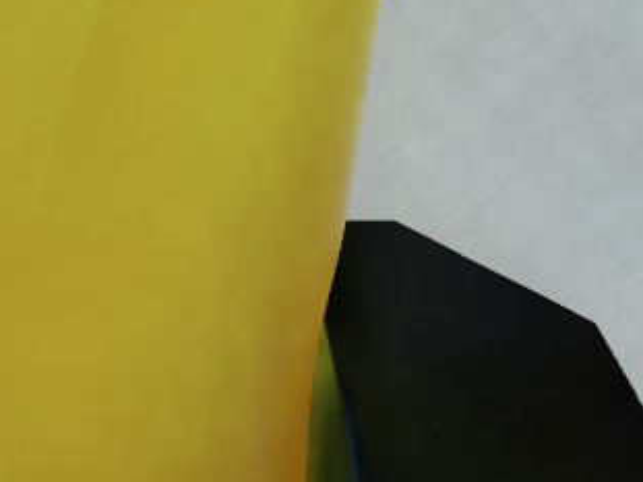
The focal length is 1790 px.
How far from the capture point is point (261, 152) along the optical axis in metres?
0.064

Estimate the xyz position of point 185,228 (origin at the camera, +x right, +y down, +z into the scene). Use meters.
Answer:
(-0.005, 0.000, 0.063)

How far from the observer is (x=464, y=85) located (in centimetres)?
10.5

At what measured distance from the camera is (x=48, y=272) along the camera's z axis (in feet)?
0.205

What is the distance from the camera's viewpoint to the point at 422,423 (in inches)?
2.75

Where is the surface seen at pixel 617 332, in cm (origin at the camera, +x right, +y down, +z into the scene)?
(1.8, 0.6, 11.3)

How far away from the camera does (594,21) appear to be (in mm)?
100

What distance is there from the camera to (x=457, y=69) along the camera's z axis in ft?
0.344

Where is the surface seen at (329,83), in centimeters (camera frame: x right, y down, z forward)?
(0.0, -0.6, 6.5)

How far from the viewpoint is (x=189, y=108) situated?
2.45 inches

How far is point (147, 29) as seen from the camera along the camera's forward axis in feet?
0.202

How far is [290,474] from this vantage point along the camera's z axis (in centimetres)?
7.3
